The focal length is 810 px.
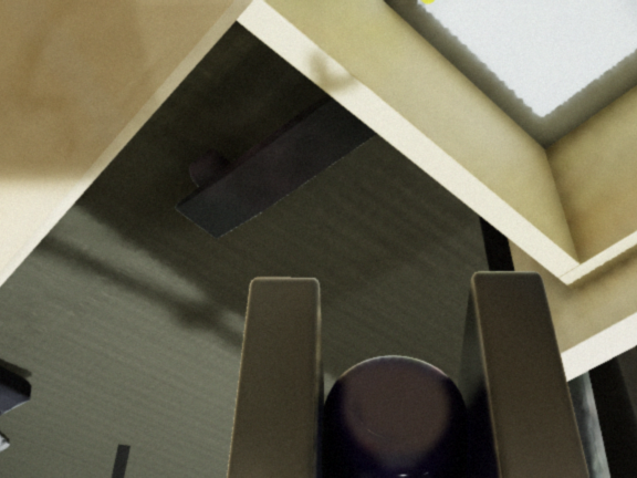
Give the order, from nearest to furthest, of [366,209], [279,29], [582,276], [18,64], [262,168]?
[18,64], [279,29], [582,276], [262,168], [366,209]

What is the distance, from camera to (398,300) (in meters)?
1.32

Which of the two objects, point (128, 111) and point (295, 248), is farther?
point (295, 248)

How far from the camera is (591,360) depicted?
1.125ft

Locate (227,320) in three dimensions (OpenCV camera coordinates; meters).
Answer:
(-0.153, 0.136, 1.357)

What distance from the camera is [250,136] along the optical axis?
1.09m

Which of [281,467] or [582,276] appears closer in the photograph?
[281,467]

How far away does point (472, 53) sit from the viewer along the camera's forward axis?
1.187 ft

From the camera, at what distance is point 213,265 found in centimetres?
126.3

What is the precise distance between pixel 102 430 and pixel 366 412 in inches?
63.49

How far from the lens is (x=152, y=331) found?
1379 millimetres

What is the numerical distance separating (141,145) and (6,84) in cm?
99.6

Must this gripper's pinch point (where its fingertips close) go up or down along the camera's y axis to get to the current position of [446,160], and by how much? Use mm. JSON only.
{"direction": "up", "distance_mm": 41}

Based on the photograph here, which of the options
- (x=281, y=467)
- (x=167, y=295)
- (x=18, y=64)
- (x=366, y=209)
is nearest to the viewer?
(x=281, y=467)

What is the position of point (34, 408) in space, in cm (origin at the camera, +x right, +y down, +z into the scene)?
(-53.6, 32.1, 154.5)

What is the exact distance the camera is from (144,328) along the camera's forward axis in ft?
4.50

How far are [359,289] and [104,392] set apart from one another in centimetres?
54.5

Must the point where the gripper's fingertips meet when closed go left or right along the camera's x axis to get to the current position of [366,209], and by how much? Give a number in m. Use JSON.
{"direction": "right", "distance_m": 0.062}

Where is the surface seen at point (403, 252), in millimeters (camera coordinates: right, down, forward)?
(131, 21, 1239)

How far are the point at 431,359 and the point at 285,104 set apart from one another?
59.4 centimetres

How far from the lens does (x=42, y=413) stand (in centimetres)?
155.5

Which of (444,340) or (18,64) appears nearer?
(18,64)

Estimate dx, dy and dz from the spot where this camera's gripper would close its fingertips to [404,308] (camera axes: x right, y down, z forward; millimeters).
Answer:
(134, 103, 1240)

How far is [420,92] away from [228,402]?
1.28 m

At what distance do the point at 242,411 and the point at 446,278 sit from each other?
1.23 meters

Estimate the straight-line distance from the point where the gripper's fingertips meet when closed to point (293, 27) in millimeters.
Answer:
192

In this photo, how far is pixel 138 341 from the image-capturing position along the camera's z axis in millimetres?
1399
